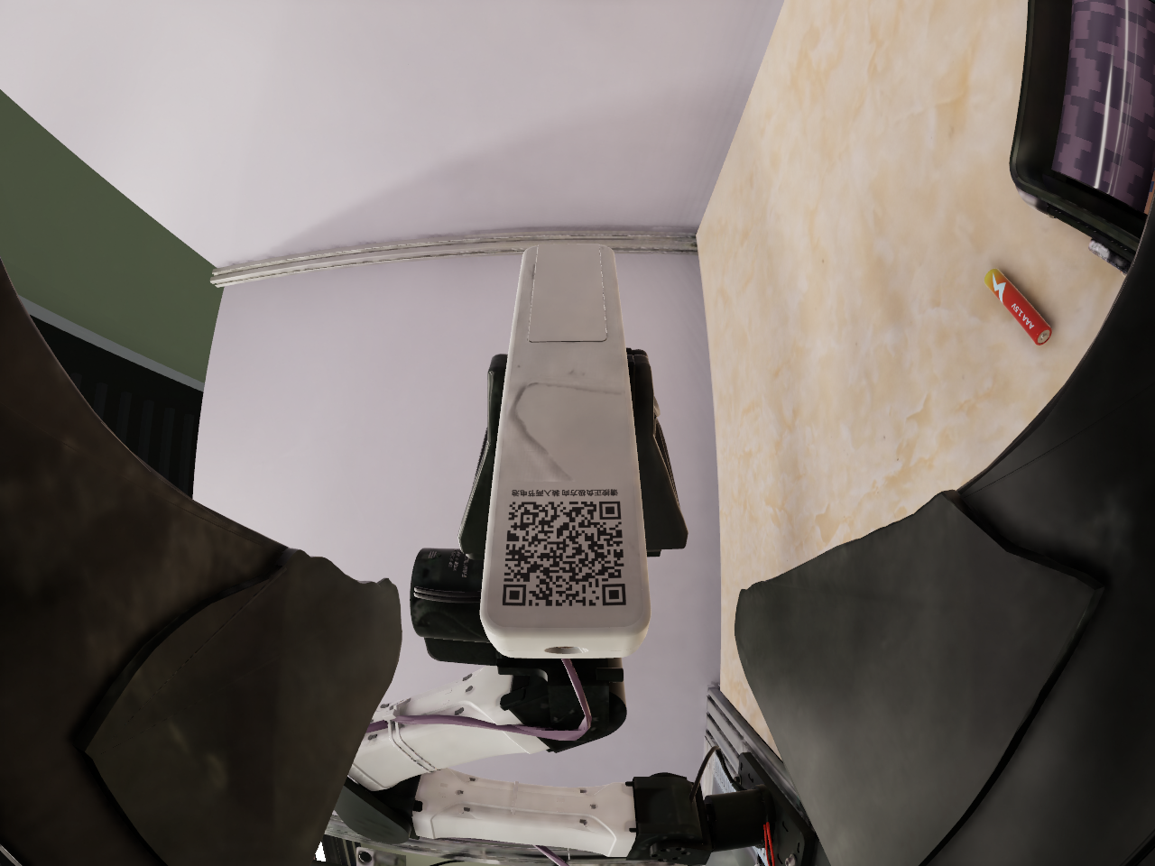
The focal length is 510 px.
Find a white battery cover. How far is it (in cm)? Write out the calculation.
Location: (555, 304)
Opposite edges: (532, 293), (602, 292)
Span in the image = sqrt((602 - 532)**2 + (293 - 292)**2) = 70 px
Real span ~ 2.4 cm
Depth = focal length * real span / span in the image = 510 * 2.4 / 70 = 17.5 cm
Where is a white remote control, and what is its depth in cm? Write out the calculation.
Location: (556, 411)
Opposite edges: (495, 451), (636, 451)
Span in the image = 636 - 495 = 141 px
Real span ~ 3.5 cm
Depth = focal length * real span / span in the image = 510 * 3.5 / 141 = 12.7 cm
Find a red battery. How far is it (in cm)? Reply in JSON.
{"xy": [1039, 338], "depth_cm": 14.6}
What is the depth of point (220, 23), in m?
0.32
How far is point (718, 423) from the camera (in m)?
0.70
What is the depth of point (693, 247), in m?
0.80
